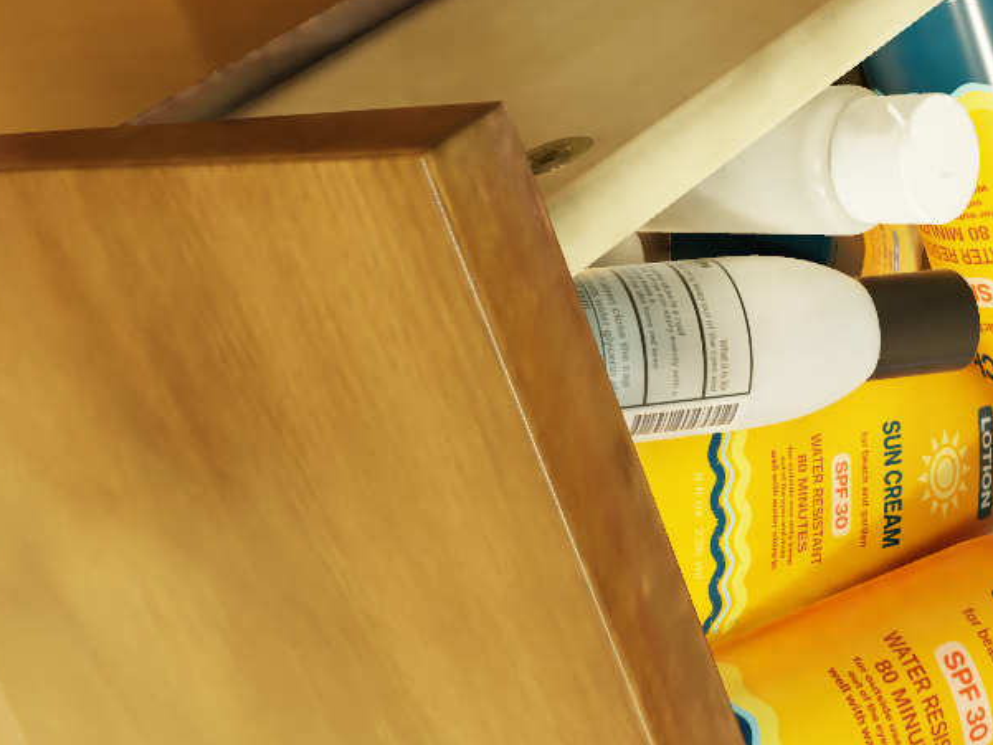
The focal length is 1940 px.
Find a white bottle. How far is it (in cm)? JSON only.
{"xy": [760, 344], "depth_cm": 43.6}
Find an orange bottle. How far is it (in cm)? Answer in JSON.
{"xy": [983, 650], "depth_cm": 48.2}
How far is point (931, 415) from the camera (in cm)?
53.0
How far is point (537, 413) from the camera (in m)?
0.25
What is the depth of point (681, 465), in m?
0.47
